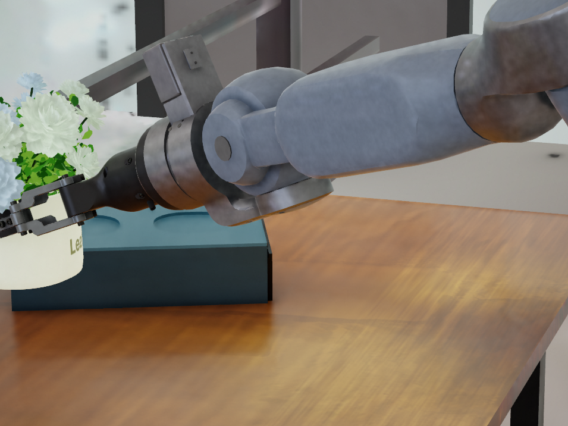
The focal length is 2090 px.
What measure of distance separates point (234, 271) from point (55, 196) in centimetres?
26.8

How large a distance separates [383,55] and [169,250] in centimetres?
56.1

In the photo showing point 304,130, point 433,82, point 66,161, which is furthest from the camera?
point 66,161

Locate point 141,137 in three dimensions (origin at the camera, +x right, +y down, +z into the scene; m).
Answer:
(-0.109, -0.058, 1.608)

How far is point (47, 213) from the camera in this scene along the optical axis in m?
1.710

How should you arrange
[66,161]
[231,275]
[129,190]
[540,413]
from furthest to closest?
[540,413]
[231,275]
[66,161]
[129,190]

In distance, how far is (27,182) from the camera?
1.744 meters

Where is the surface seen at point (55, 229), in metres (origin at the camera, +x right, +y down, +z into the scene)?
(-0.181, 0.013, 1.646)

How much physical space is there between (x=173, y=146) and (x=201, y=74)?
62 millimetres

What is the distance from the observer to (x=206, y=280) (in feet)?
6.327

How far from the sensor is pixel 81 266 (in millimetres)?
1762

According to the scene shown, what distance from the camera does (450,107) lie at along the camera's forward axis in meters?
1.333

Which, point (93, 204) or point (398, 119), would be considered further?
point (93, 204)

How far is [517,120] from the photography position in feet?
4.279

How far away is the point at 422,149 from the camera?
1.355m

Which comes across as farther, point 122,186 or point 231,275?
point 231,275

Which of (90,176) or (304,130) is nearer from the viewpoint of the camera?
(304,130)

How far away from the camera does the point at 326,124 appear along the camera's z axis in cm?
141.6

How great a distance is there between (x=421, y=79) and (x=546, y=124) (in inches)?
3.46

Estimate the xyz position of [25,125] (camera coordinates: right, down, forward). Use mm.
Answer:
(-206, -70, 1666)

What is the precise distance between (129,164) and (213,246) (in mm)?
309

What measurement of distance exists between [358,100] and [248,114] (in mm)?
141

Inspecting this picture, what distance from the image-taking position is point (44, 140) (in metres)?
1.671
